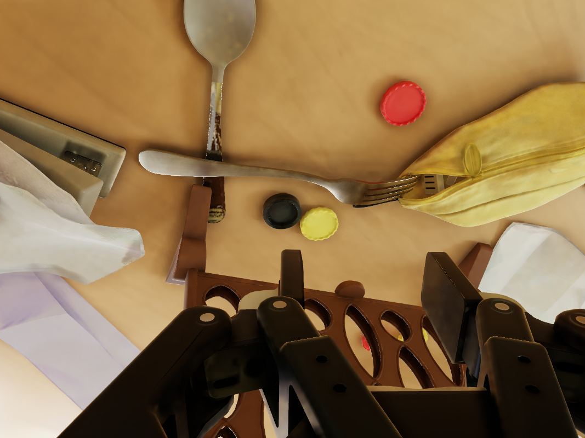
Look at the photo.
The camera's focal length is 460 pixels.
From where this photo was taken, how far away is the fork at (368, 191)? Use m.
about 0.335 m
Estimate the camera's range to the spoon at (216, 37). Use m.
about 0.284 m
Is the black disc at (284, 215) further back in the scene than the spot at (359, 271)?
no
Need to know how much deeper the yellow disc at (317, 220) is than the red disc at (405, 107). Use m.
about 0.053 m
